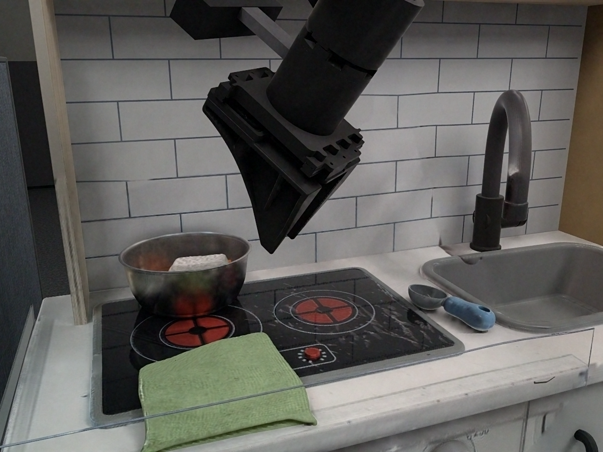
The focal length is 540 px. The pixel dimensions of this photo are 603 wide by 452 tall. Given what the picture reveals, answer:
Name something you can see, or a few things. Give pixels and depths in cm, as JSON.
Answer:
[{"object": "silver metal bowl", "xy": [190, 285], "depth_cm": 45.6}, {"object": "blue handled spoon", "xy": [435, 296], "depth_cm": 51.7}]

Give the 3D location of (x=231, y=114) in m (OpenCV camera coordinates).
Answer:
(-0.048, -0.076, 0.369)

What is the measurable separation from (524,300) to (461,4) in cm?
35.7

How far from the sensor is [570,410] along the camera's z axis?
0.431 m

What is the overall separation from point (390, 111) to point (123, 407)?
16.33 inches

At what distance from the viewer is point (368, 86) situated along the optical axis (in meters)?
0.592

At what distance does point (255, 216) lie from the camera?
1.357 feet

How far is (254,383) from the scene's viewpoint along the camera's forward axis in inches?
14.33

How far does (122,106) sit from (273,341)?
0.865 ft

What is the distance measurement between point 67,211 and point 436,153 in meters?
0.411

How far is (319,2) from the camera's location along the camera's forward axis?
0.336 metres

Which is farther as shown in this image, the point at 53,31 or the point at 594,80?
the point at 594,80

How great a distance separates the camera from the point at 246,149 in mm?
384

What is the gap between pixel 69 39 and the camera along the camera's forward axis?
48.3 centimetres

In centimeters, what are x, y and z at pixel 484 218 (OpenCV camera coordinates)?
(21.9, -0.9, 64.7)

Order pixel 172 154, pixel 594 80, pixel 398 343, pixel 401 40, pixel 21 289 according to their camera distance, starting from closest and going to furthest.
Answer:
pixel 398 343
pixel 172 154
pixel 401 40
pixel 594 80
pixel 21 289

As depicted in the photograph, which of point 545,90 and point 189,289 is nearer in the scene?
point 189,289

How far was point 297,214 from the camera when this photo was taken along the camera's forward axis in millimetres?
381
